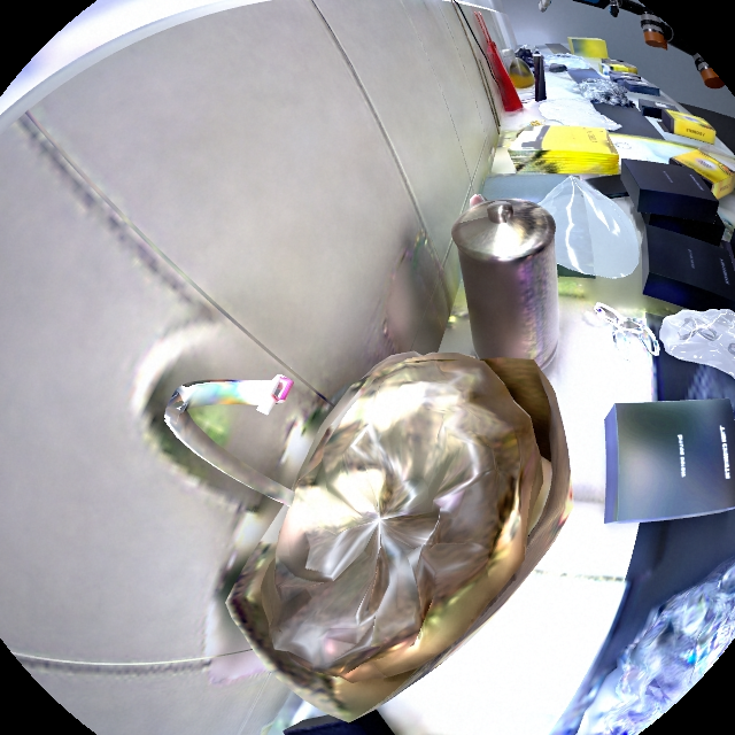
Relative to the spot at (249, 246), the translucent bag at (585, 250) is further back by 7.6 in.
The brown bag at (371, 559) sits 5.6 in from the camera.
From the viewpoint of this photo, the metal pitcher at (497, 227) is 9.5 in away.
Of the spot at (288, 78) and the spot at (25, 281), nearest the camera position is the spot at (25, 281).
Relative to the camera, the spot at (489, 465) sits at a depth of 5.7 in.
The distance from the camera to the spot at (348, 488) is 6.5 in.
